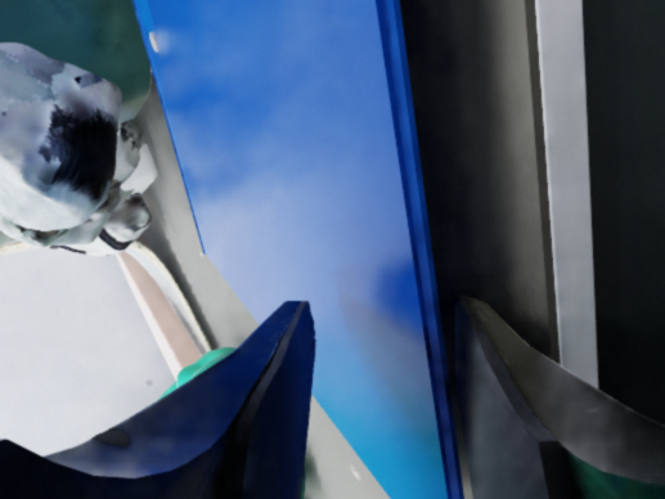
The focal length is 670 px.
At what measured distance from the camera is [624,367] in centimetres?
12.2

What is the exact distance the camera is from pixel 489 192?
122mm

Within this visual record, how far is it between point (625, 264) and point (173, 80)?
202 mm

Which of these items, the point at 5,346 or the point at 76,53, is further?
the point at 5,346

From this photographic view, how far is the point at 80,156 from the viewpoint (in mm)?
322

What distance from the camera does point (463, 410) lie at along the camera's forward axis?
133mm

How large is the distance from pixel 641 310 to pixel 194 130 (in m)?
0.188

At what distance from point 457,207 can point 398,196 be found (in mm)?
29

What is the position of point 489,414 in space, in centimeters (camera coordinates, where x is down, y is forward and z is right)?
(2.6, 10.2, 2.4)

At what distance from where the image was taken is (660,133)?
0.098m

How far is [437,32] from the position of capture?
4.71 inches

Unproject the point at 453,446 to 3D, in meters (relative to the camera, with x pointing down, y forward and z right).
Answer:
(0.038, 0.128, 0.024)

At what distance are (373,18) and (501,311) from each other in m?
0.065

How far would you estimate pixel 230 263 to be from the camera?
11.13 inches

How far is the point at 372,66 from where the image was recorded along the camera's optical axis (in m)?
0.101

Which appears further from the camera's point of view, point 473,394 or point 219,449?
point 473,394

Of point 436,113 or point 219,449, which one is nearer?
point 219,449
